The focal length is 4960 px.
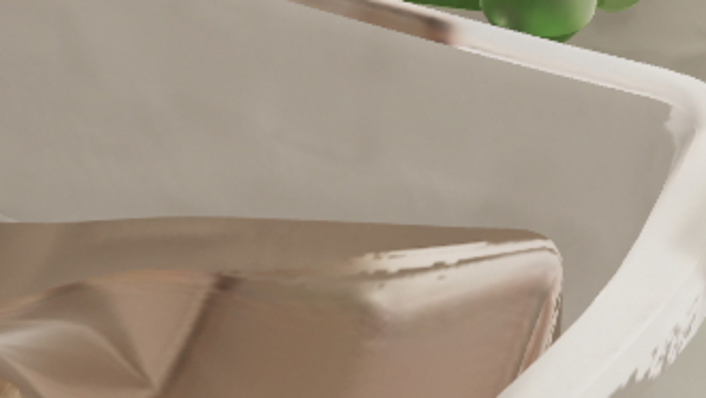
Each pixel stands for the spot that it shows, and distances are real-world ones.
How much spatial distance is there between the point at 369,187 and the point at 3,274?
2.74 inches

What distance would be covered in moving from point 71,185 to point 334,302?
7.7 cm

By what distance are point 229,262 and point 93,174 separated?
0.165ft

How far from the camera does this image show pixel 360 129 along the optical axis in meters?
0.908

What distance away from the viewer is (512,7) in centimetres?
200.7

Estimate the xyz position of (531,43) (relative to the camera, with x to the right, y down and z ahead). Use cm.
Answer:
(3.2, -2.8, 89.5)

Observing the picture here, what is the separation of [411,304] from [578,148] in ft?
0.136

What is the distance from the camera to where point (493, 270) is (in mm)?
882

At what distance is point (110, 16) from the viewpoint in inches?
36.22

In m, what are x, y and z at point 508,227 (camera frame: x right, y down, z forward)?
(0.028, 0.005, 0.902)

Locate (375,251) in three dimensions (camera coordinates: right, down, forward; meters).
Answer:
(0.004, 0.009, 0.896)

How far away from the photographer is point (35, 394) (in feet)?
2.654

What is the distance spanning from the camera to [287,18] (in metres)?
0.904

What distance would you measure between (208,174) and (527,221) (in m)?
0.066

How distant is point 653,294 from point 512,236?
0.246 feet

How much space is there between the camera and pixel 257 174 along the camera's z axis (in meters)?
0.924

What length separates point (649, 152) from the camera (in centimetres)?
88.3

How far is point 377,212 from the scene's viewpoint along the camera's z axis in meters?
0.915
